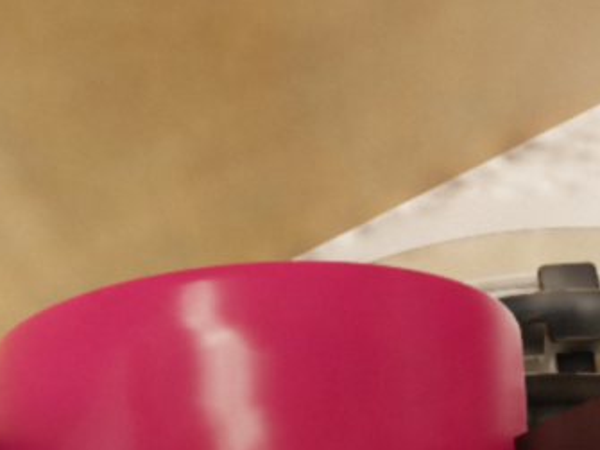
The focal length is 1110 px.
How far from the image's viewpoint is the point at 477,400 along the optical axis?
2.78 inches

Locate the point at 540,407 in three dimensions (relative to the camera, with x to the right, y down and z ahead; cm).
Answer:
(2.5, 1.9, 11.7)

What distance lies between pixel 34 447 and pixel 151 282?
0.013 meters

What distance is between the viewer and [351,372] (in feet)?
0.218

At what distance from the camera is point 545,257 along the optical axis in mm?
136

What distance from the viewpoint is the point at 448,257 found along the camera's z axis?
5.43 inches

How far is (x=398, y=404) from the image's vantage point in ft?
0.219

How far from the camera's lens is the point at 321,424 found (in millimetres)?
64

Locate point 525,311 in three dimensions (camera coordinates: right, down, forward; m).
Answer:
(0.025, 0.010, 0.124)

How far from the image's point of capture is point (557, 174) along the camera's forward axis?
0.158 metres

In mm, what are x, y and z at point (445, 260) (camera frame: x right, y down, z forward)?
(18, 4, 138)

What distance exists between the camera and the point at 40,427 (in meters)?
0.068

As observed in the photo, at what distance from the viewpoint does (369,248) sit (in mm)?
154

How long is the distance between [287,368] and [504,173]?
0.327 feet

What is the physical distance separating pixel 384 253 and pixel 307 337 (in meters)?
0.088
